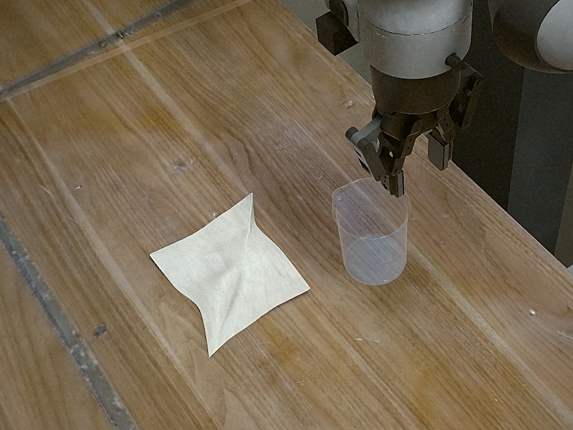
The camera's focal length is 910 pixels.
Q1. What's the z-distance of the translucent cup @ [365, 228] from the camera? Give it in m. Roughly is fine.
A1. About 1.00 m.

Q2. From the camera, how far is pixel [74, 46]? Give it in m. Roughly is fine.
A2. About 1.27 m.

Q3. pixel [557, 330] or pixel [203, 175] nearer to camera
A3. Pixel [557, 330].

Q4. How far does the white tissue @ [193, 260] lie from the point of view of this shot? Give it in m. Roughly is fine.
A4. About 1.02 m.

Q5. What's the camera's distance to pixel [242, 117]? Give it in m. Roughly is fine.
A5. About 1.15 m.

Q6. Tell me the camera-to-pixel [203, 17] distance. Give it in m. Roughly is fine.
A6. About 1.27 m.

